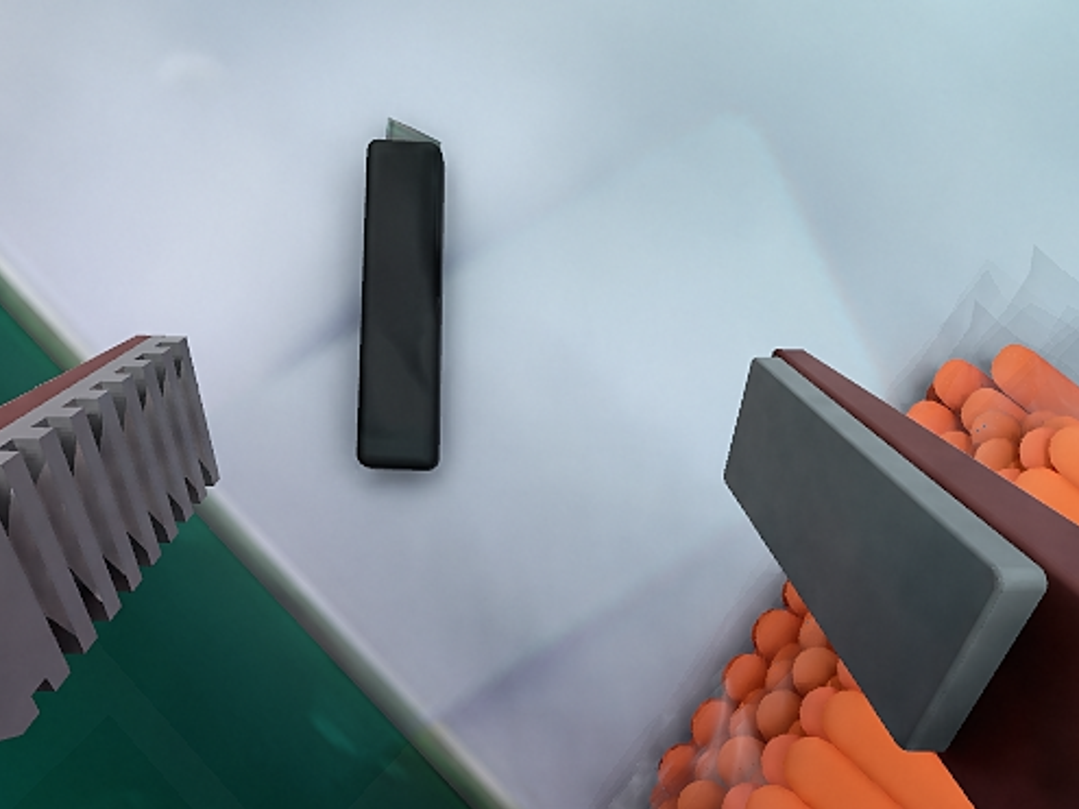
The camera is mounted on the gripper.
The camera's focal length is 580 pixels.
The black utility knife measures twenty-three millimetres across.
